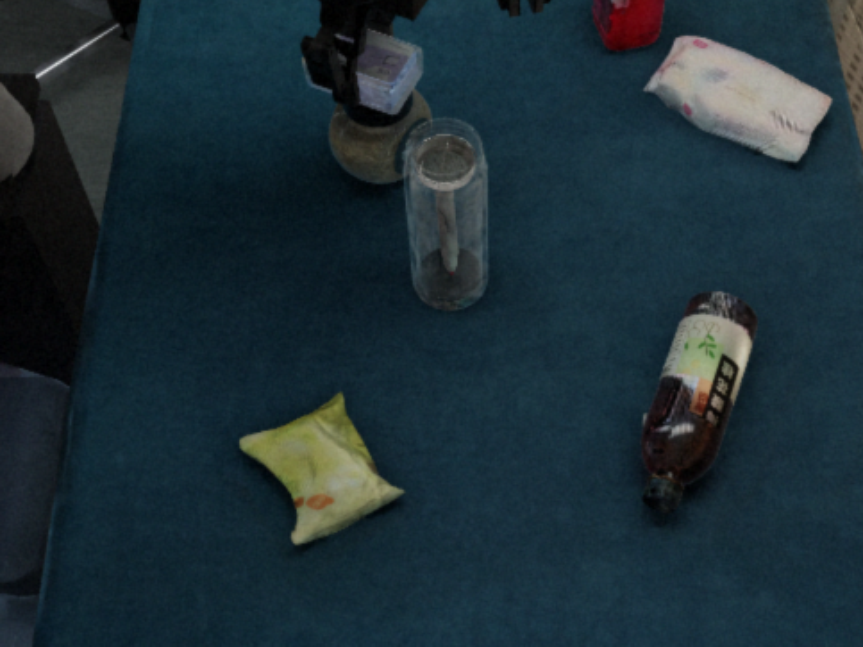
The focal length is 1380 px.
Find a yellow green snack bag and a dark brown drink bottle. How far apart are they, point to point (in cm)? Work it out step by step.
Yellow green snack bag: at (310, 467), depth ≈ 108.7 cm
Dark brown drink bottle: at (713, 336), depth ≈ 113.3 cm
Gap in the image plane ≈ 33.9 cm
Depth gap = 113.3 − 108.7 = 4.6 cm
Distance = √(gap in the image plane² + depth gap²) = √(33.9² + 4.6²) = 34.2 cm
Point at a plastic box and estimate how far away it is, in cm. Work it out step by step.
Pixel: (392, 58)
Opposite edges: (375, 108), (398, 39)
Apparent size = √((398 − 375)² + (108 − 39)²) = 73 px
True size ≈ 6.4 cm
Distance = focal length × true size ÷ apparent size = 1380 × 6.4 ÷ 73 = 121.0 cm
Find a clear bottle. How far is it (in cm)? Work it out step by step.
Pixel: (444, 226)
Opposite edges: (407, 214), (487, 214)
Apparent size = 487 − 407 = 80 px
True size ≈ 6.5 cm
Distance = focal length × true size ÷ apparent size = 1380 × 6.5 ÷ 80 = 112.1 cm
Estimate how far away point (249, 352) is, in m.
1.178
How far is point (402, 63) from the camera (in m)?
1.165
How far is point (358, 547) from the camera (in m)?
1.085
